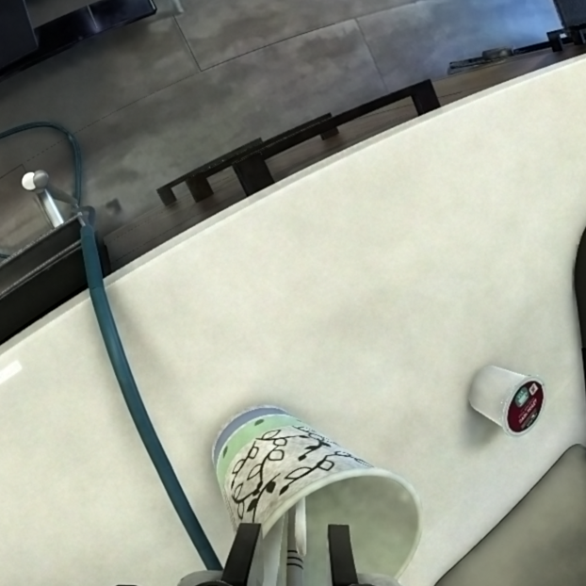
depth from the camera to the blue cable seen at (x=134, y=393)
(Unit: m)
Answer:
about 0.220 m
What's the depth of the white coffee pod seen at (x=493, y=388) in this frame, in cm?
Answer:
about 33.2 cm
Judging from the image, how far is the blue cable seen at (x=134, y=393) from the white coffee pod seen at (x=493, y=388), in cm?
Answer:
about 25.1 cm
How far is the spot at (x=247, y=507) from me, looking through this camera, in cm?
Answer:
about 19.8 cm
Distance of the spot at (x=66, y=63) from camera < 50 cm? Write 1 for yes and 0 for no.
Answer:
0
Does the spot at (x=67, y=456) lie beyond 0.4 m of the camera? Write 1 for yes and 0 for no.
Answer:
0
